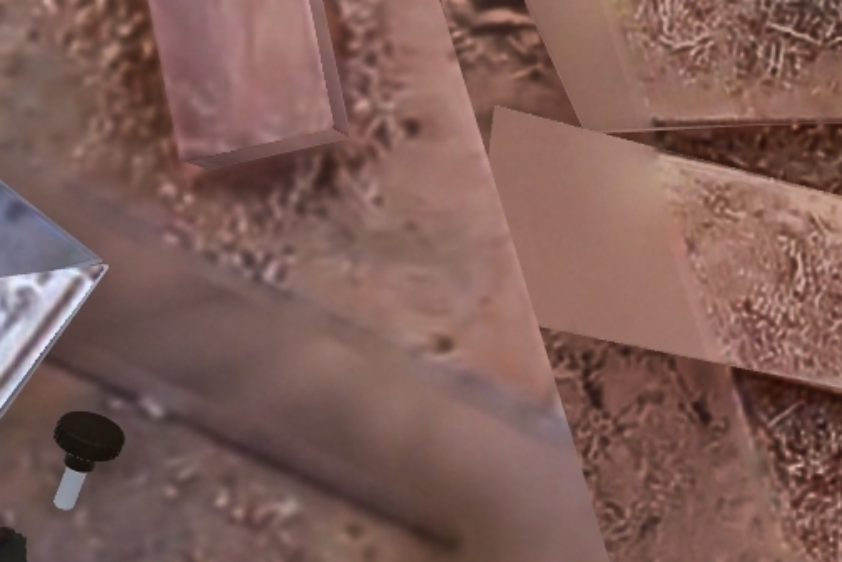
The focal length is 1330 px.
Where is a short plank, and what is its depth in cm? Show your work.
Position in the image: (608, 204)
Edges: (756, 371), (804, 185)
Size in pixels = √((804 - 756)² + (371 - 185)²) = 192 px
Real size ≈ 15.2 cm
Distance = focal length · real size / size in pixels = 1330 · 15.2 / 192 = 105.3 cm
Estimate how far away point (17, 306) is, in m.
0.319
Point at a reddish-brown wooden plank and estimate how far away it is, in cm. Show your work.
Position in the image: (219, 19)
Edges: (155, 39), (324, 5)
Size in pixels = √((324 - 155)² + (39 - 5)²) = 172 px
Real size ≈ 4.1 cm
Distance = focal length · real size / size in pixels = 1330 · 4.1 / 172 = 31.7 cm
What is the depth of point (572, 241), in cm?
105.6
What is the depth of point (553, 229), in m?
1.055
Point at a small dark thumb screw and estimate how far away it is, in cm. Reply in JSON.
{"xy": [102, 434], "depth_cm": 32.3}
